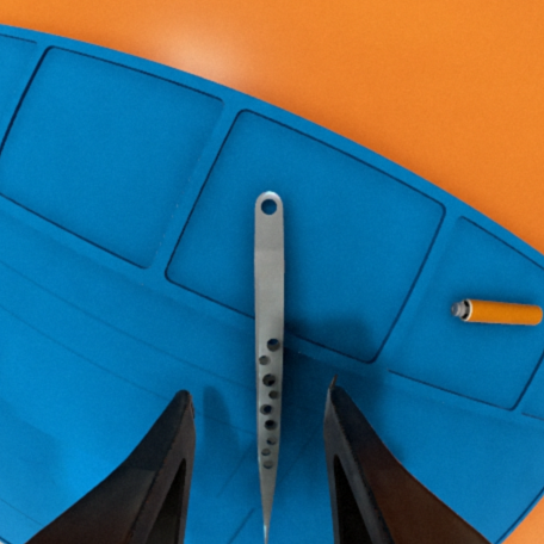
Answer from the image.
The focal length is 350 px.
Q: Give the end-effector-frame move to the orange cylinder @ column 486, row 315, all three parts.
[a] right 82mm, then up 13mm, then forward 21mm
[b] left 82mm, then up 13mm, then forward 21mm
A: [a] right 82mm, then up 13mm, then forward 21mm
Q: Can you see if the surface at column 230, row 42 is left of the fingertips?
[a] No
[b] Yes
A: [b] Yes
Q: how much further forward from fingertips to the surface at column 230, row 42
[a] 34mm
[b] 17mm
[c] 136mm
[d] 68mm
A: [d] 68mm
